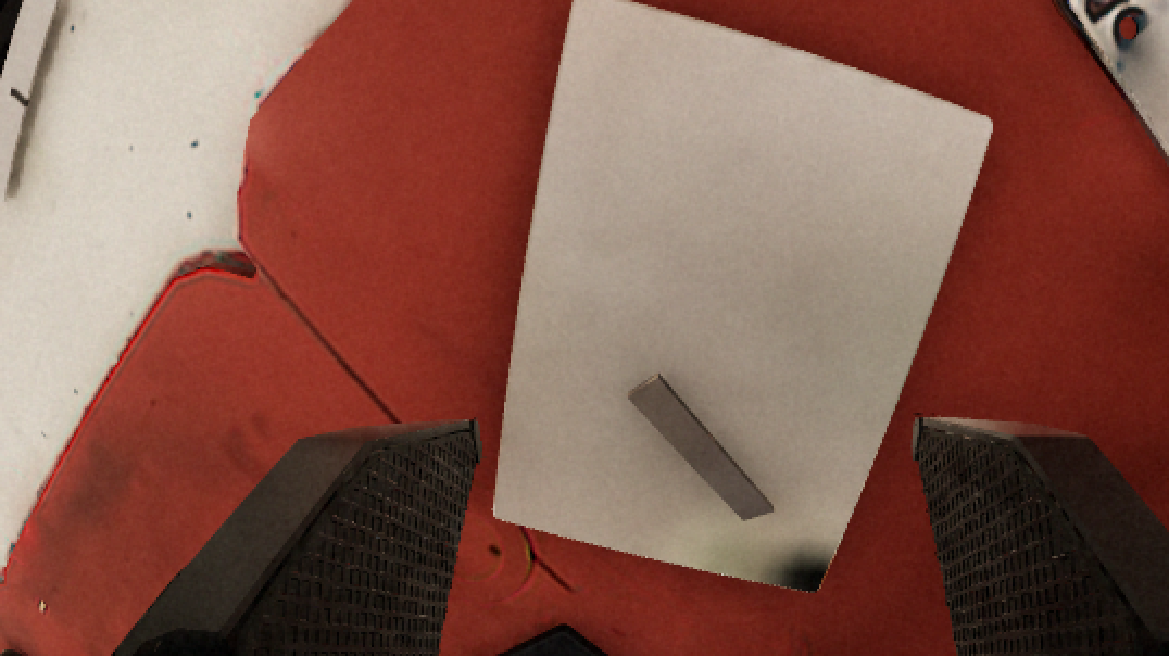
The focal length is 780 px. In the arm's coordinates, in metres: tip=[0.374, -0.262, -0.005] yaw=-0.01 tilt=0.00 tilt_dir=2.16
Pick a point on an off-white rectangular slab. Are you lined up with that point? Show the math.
Off-white rectangular slab: pixel (802, 187)
Where the gripper would land: (707, 348)
Offset right in the picture ≈ 0.013 m
Offset up in the picture ≈ 0.025 m
Picture right, in the arm's axes = (cos(yaw), sin(yaw)) = (cos(-0.01), sin(-0.01)) = (1.000, -0.010)
Picture up, in the arm's axes = (-sin(yaw), cos(yaw)) = (0.010, 1.000)
Move = offset right × picture right + offset up × picture up = 0.013 × (1.000, -0.010) + 0.025 × (0.010, 1.000) = (0.013, 0.025) m
New position = tip + move = (0.374, -0.262) + (0.013, 0.025) = (0.387, -0.237) m
Length of the move = √(0.013² + 0.025²) = 0.028 m
Lined up (within 0.02 m)? 0.028 ≥ 0.02, so no
